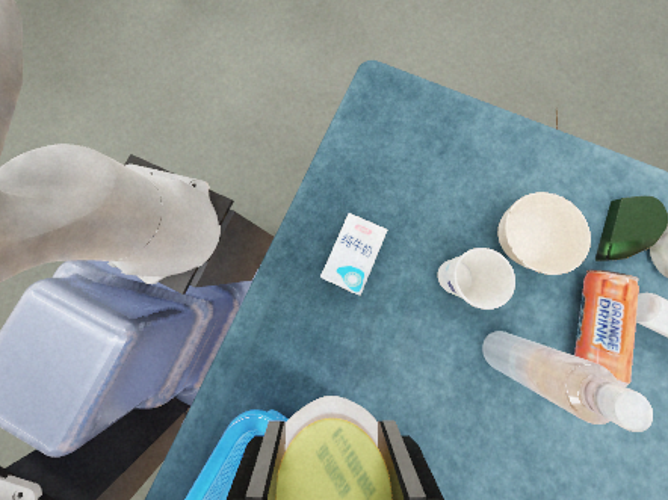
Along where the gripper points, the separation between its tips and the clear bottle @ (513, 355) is 24.6cm.
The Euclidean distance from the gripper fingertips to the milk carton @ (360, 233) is 31.9cm.
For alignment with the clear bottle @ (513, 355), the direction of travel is right.
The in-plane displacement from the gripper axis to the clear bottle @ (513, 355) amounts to 24.1cm to the right and 6.6cm down.
